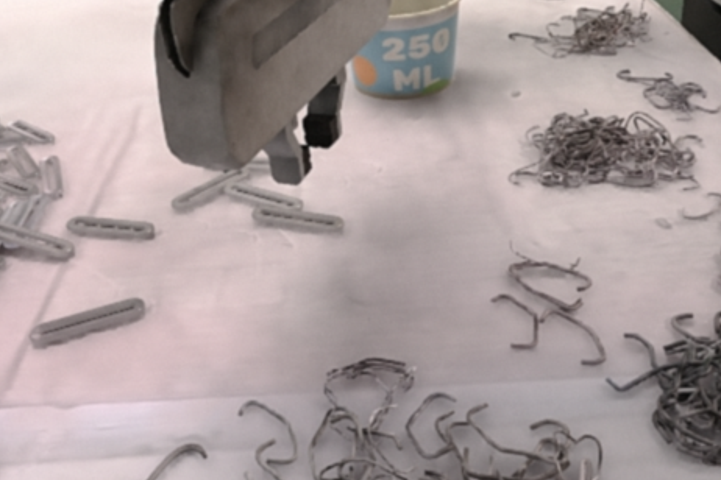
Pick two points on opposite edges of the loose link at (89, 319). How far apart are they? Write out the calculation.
True span ≈ 5.9 cm
Opposite edges: (29, 337), (144, 304)
Span in pixels = √((144 - 29)² + (337 - 304)²) = 120 px
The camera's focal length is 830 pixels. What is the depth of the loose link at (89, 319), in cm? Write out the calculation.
Distance from the camera = focal length · true span / span in pixels = 830 · 5.9 / 120 = 40.8 cm
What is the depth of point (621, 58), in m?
0.661
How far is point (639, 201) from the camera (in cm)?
48.1
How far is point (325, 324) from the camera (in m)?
0.414
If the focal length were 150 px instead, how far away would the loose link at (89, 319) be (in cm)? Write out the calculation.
Distance from the camera = focal length · true span / span in pixels = 150 · 5.9 / 120 = 7.4 cm
